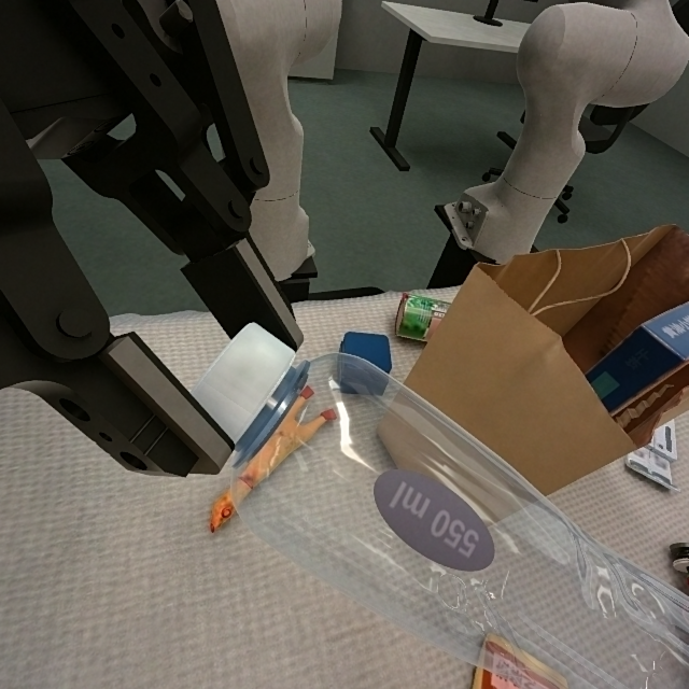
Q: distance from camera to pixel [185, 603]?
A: 350 millimeters
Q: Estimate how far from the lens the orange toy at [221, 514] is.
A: 383 millimeters
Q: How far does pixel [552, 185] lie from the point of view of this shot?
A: 655 millimeters
